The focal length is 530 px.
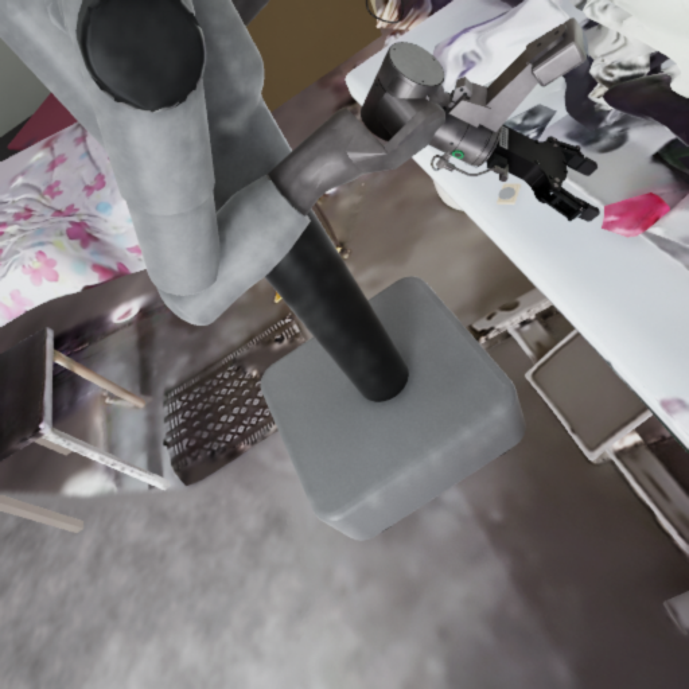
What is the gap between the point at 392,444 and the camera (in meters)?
1.15

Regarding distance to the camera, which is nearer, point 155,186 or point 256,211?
point 155,186

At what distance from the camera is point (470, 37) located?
3.017ft

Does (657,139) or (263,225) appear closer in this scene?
(263,225)

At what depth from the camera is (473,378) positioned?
115.4cm

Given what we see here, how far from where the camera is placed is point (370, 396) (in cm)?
119.7

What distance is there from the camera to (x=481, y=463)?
1225mm

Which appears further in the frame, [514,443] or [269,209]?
[514,443]

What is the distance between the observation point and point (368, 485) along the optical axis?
3.680ft

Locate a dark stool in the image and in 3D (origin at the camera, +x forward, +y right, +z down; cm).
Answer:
(19, 385), at (143.9, -89.0, 11.2)

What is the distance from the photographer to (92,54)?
1.148ft

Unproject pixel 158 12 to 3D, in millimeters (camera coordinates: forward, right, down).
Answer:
(350, -124, -221)

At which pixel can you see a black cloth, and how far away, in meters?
[637,93], 0.594 meters

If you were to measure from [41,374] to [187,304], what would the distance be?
41.06 inches

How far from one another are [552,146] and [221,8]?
0.40m

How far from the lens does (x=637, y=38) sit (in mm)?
573

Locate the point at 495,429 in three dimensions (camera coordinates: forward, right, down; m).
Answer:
(1.131, 0.326, 0.184)

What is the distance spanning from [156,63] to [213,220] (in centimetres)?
18.5

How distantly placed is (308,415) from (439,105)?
84.8cm
